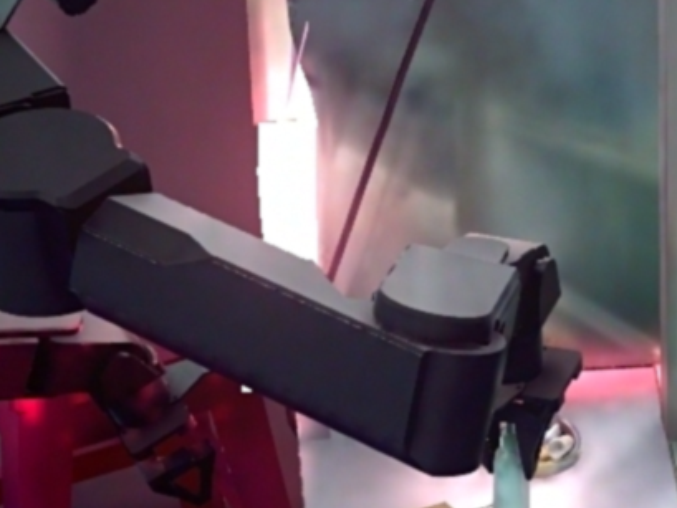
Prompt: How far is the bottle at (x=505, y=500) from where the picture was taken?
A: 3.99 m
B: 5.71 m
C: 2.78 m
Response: C

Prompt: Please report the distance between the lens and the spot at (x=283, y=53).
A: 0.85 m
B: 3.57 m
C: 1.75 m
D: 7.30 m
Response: B

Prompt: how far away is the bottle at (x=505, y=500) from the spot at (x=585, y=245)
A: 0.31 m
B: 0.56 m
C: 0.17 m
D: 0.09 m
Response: A

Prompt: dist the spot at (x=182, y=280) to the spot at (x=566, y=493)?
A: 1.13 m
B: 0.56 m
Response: B

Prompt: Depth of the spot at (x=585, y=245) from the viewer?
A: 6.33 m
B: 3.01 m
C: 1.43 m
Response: B

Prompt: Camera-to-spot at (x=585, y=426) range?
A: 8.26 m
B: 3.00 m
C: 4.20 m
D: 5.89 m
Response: B

